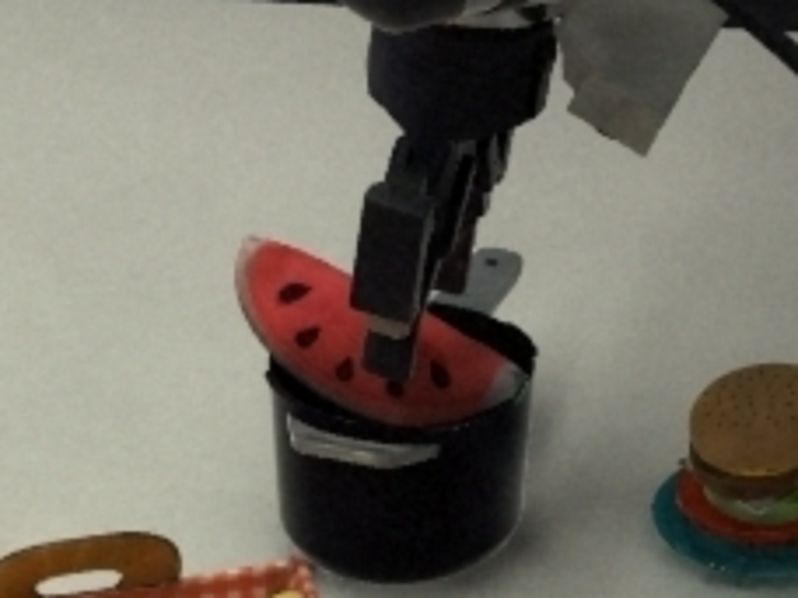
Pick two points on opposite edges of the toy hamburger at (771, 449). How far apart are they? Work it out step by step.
Physical size ≈ 7.9 cm
Opposite edges: (771, 364), (771, 548)
Size in pixels = 548 − 364 = 184 px
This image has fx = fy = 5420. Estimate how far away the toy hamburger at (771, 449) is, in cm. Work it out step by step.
Distance from the camera = focal length × physical size / size in pixels = 5420 × 7.9 / 184 = 232.7 cm
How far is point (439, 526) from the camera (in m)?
2.299
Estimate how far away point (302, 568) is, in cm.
215.5
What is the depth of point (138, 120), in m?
2.690
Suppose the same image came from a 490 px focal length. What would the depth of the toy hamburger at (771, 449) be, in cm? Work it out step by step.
Distance from the camera = focal length × physical size / size in pixels = 490 × 7.9 / 184 = 21.0 cm
